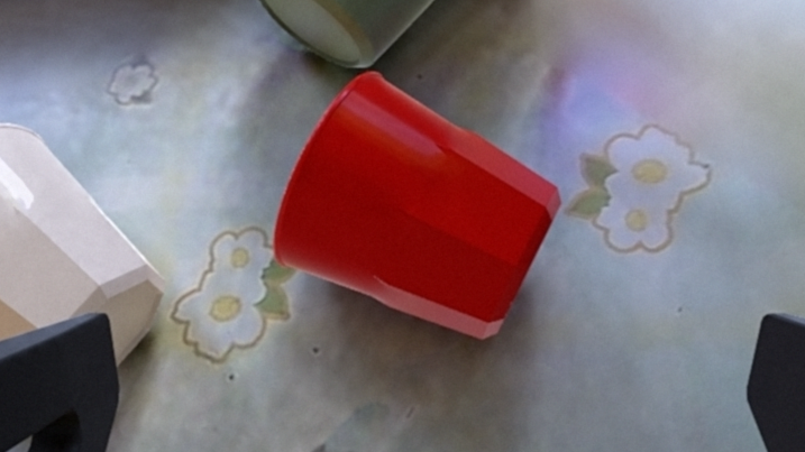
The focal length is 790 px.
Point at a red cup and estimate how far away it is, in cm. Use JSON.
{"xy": [410, 172], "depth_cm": 20.7}
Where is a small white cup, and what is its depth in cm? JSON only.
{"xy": [44, 256], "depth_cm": 22.1}
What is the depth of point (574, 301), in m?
0.243
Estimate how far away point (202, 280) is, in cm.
26.6
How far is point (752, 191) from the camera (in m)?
0.250
